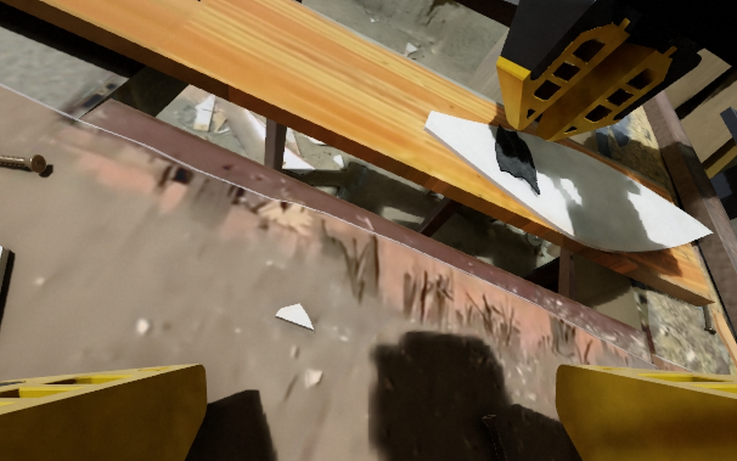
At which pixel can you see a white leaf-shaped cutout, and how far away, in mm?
(563, 175), 217 mm

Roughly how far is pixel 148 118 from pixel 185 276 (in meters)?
0.095

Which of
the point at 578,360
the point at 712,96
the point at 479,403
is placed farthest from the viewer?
the point at 712,96

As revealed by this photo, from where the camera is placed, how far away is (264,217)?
147 mm

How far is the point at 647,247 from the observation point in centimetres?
20.9

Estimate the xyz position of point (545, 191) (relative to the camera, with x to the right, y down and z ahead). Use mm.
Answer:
(113, -25, 201)

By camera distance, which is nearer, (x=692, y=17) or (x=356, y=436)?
(x=692, y=17)

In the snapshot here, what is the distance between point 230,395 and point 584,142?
0.371 metres

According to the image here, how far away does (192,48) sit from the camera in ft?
0.532

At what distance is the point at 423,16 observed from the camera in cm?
149.9

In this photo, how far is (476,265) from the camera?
180 mm

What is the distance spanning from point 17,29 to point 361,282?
8.83 inches

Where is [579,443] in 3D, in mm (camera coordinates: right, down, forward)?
(52, 53, 77)

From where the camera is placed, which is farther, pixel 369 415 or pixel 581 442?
pixel 369 415

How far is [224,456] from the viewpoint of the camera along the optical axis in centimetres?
10.0

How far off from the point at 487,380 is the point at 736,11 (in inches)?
6.14

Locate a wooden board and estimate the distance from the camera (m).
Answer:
[298, 76], 0.179 m

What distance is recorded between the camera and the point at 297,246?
14.5 centimetres

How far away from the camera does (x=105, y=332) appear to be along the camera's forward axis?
0.350 ft

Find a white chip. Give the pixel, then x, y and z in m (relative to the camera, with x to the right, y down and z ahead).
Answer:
(302, 318), at (-0.027, 0.036, 0.126)
